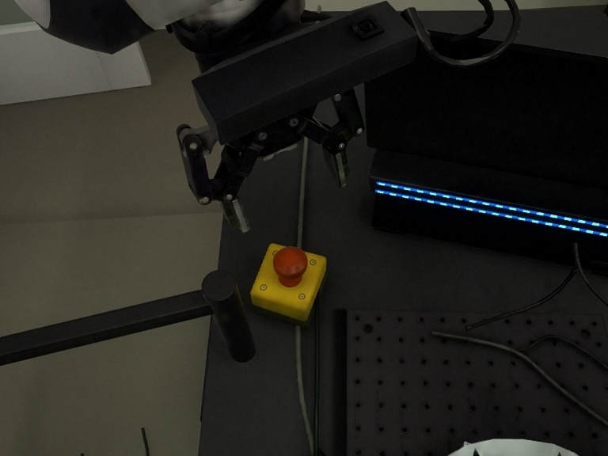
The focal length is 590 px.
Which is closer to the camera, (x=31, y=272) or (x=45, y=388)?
(x=45, y=388)

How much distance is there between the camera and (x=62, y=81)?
6.277 feet

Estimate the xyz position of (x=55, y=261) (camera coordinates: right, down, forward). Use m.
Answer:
(-0.709, 0.096, 1.671)

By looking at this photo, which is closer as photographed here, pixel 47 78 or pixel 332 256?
pixel 332 256

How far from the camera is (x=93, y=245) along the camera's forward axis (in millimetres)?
1695

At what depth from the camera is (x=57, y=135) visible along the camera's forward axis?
190.1 centimetres

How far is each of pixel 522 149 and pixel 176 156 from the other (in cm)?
140.6

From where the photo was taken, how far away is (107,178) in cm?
181.1

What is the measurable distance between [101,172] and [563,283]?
1.51 metres

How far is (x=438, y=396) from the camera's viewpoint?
65.6cm

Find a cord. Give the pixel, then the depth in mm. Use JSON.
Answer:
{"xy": [535, 342], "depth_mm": 674}

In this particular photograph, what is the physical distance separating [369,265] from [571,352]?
0.838 feet

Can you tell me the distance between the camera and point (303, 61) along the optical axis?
1.087 feet

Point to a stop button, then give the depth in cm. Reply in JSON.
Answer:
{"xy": [294, 282], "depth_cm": 67.1}

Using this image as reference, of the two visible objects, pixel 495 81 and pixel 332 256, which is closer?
pixel 495 81

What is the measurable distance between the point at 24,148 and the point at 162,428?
1.03 metres

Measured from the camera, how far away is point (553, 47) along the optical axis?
3.055 ft

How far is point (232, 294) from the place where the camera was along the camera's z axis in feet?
1.75

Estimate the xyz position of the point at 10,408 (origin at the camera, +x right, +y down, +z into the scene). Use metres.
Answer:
(-0.736, 0.452, 1.468)
